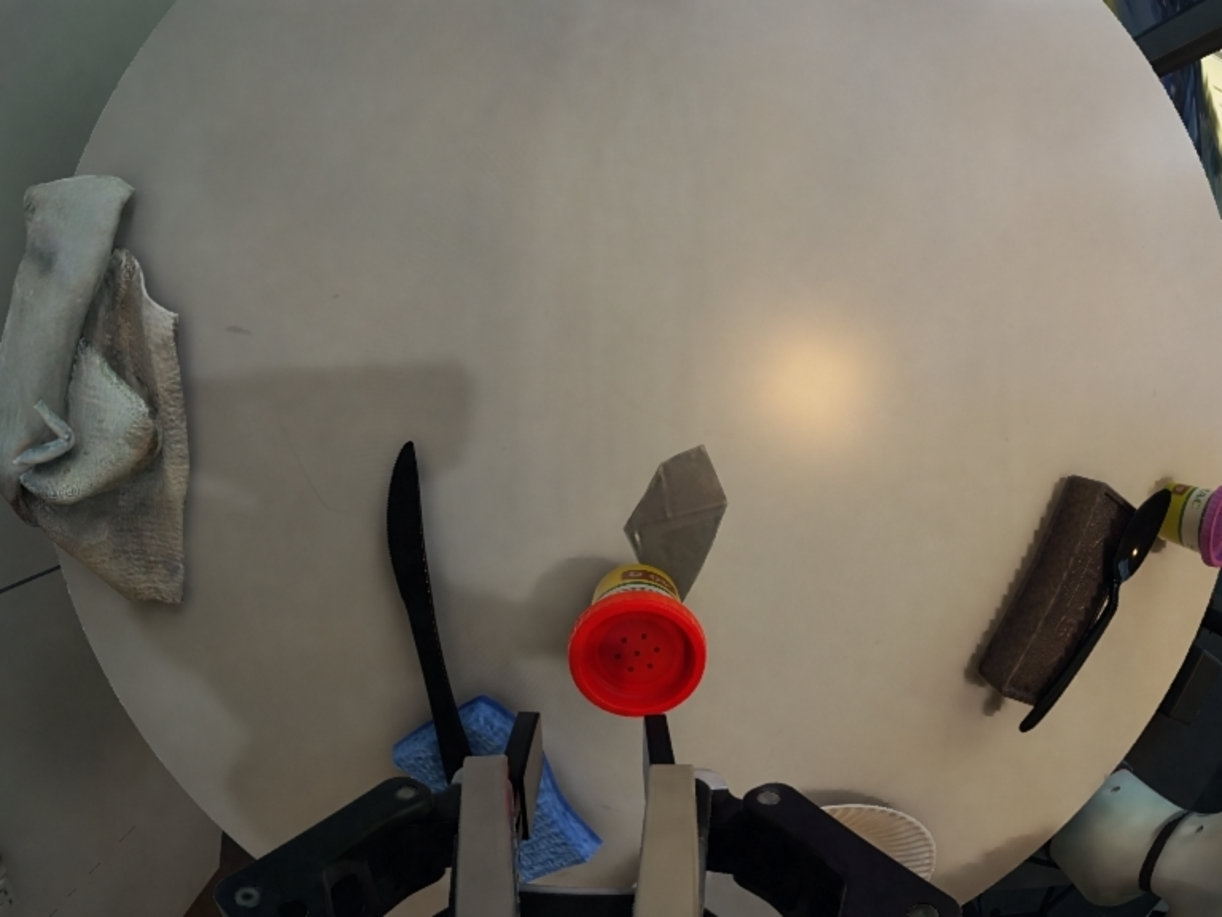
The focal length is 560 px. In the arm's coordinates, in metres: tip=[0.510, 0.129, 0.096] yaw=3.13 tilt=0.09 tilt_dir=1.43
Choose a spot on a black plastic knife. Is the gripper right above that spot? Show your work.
Black plastic knife: at (411, 561)
Where the gripper would land: (597, 669)
Error right in the picture ≈ -0.084 m
Error up in the picture ≈ 0.029 m
Picture right, in the arm's axes = (cos(yaw), sin(yaw)) = (cos(3.13), sin(3.13)) = (-1.000, 0.012)
Picture up, in the arm's axes = (-sin(yaw), cos(yaw)) = (-0.012, -1.000)
Move = error right * picture right + error up * picture up = -0.084 * (-1.000, 0.012) + 0.029 * (-0.012, -1.000) = (0.084, -0.030) m
New position = tip + move = (0.510, 0.129) + (0.084, -0.030) = (0.594, 0.099) m
Distance to move = sqrt(0.084^2 + (-0.030)^2) = 0.089 m
Lined up (within 0.02 m)? 0.089 >= 0.02, so no
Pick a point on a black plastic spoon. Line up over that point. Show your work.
Black plastic spoon: at (1143, 535)
Where the gripper would land: (597, 669)
Error right in the picture ≈ 0.303 m
Error up in the picture ≈ 0.037 m
Picture right, in the arm's axes = (cos(yaw), sin(yaw)) = (cos(3.13), sin(3.13)) = (-1.000, 0.012)
Picture up, in the arm's axes = (-sin(yaw), cos(yaw)) = (-0.012, -1.000)
Move = error right * picture right + error up * picture up = 0.303 * (-1.000, 0.012) + 0.037 * (-0.012, -1.000) = (-0.303, -0.033) m
New position = tip + move = (0.510, 0.129) + (-0.303, -0.033) = (0.207, 0.096) m
Distance to move = sqrt((-0.303)^2 + (-0.033)^2) = 0.305 m
Lined up before the move (within 0.02 m)? 0.305 >= 0.02, so no
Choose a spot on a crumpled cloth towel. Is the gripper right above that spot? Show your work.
Crumpled cloth towel: at (72, 403)
Where the gripper would land: (597, 669)
Error right in the picture ≈ -0.275 m
Error up in the picture ≈ 0.110 m
Picture right, in the arm's axes = (cos(yaw), sin(yaw)) = (cos(3.13), sin(3.13)) = (-1.000, 0.012)
Picture up, in the arm's axes = (-sin(yaw), cos(yaw)) = (-0.012, -1.000)
Move = error right * picture right + error up * picture up = -0.275 * (-1.000, 0.012) + 0.110 * (-0.012, -1.000) = (0.274, -0.113) m
New position = tip + move = (0.510, 0.129) + (0.274, -0.113) = (0.784, 0.016) m
Distance to move = sqrt(0.274^2 + (-0.113)^2) = 0.296 m
Lined up (within 0.02 m)? 0.296 >= 0.02, so no
